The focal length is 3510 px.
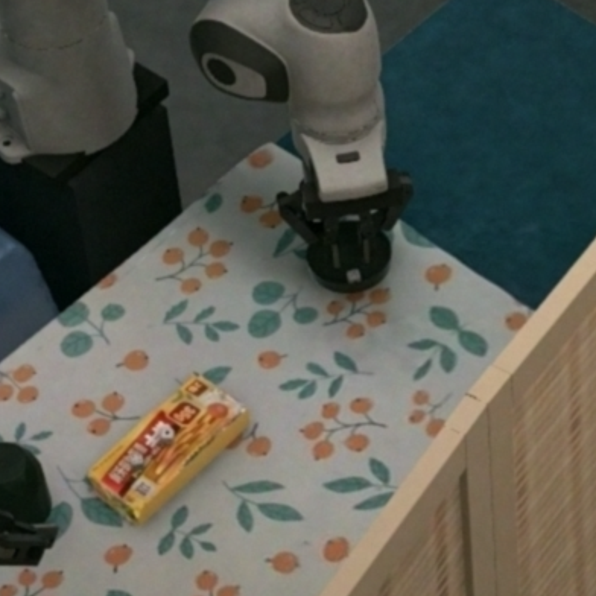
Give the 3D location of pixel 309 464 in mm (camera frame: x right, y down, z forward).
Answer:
(11, 156, 3283)

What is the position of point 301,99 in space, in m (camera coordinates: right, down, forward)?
(0.003, -0.182, 3.206)

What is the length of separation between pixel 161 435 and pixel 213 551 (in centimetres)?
12.5

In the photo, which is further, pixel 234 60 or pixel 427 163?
pixel 427 163

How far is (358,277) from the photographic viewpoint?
3.41 meters

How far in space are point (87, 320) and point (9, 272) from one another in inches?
6.61

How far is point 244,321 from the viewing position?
133.96 inches

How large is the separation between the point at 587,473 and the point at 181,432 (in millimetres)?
1018

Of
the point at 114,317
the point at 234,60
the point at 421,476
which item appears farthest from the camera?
the point at 114,317

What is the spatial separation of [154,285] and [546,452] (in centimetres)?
124.8

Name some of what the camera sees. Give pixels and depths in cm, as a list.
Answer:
- yellow snack box (221, 417): 329.5 cm

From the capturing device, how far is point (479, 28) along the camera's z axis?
3.64m

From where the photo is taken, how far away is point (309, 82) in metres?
3.18

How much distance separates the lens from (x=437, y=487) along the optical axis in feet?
6.82

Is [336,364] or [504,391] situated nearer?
[504,391]

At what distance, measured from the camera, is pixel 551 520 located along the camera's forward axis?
7.526 feet

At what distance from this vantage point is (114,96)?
3.53 m

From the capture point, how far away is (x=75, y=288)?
368.2 cm
